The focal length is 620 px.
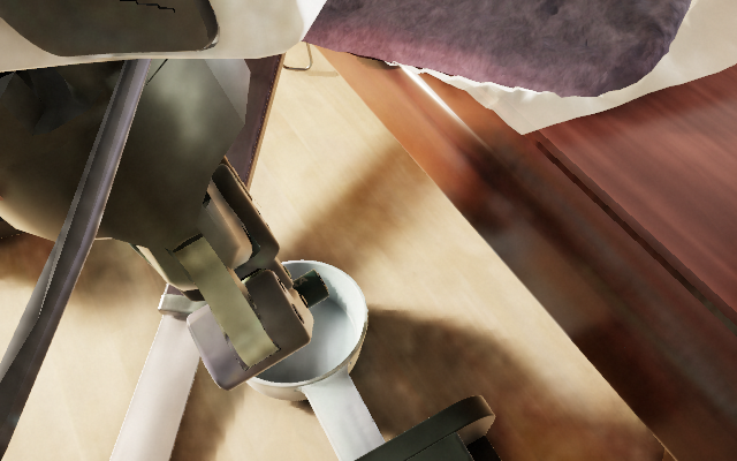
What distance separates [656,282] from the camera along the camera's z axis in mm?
145

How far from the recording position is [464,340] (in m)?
0.31

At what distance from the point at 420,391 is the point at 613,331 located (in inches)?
5.96

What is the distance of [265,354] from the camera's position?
0.542 ft

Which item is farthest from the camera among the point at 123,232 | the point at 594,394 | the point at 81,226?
the point at 594,394

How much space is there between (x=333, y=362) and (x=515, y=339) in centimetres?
9.3

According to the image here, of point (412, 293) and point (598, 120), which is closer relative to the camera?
point (598, 120)

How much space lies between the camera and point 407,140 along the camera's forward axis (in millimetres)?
216

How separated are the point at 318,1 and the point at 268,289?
0.10m

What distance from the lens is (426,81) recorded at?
0.638ft

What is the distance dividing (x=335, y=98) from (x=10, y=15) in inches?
13.74

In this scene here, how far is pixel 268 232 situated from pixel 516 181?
81 millimetres

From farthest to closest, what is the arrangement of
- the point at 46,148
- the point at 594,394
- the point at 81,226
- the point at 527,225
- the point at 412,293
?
the point at 412,293
the point at 594,394
the point at 527,225
the point at 46,148
the point at 81,226

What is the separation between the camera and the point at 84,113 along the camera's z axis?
0.12 m

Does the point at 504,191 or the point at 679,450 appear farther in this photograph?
the point at 504,191

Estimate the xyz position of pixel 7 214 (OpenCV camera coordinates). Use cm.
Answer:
(-8.4, -0.4, 14.4)

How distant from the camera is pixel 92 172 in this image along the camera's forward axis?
99 mm

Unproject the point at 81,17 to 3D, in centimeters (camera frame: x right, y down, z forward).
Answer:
(-3.8, -2.8, 8.2)

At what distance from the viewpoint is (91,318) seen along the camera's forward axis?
0.32 meters

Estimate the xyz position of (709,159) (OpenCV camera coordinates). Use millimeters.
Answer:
(92, -19, 166)

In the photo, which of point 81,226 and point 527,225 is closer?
point 81,226

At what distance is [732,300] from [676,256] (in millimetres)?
15

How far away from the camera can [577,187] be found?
16.3cm
